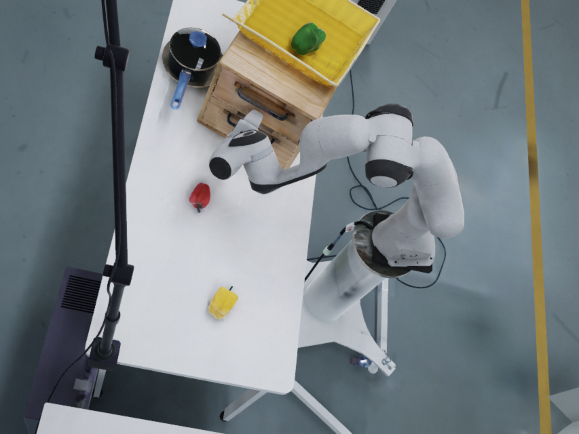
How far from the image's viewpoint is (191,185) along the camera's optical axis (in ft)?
7.090

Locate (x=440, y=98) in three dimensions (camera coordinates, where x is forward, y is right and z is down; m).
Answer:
(3.665, 0.805, -0.630)

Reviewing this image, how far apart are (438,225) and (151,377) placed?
1.312 meters

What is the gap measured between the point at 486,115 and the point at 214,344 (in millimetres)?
2344

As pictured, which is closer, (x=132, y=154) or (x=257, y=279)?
(x=257, y=279)

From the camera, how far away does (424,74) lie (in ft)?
12.159

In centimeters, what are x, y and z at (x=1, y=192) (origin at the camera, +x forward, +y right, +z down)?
(274.2, -116.7, -9.7)

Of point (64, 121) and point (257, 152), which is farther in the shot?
point (64, 121)

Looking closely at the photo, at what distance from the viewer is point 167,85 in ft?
7.530

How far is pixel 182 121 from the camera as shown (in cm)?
225.2

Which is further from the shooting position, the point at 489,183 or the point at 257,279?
the point at 489,183

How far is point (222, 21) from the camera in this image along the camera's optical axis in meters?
2.481

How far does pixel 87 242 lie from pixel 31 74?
33.03 inches

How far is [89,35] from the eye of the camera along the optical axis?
318.4cm

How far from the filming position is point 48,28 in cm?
313.5

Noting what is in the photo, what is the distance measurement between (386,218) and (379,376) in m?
0.891

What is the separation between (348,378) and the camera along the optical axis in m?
2.846

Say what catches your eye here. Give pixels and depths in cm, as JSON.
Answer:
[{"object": "yellow bell pepper", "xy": [221, 302], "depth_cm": 196.1}, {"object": "green bell pepper", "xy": [305, 38], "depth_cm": 202.5}, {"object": "pan", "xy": [189, 76], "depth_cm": 222.6}, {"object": "glass lid", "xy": [191, 49], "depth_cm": 224.8}, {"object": "red bell pepper", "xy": [200, 192], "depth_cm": 209.3}]
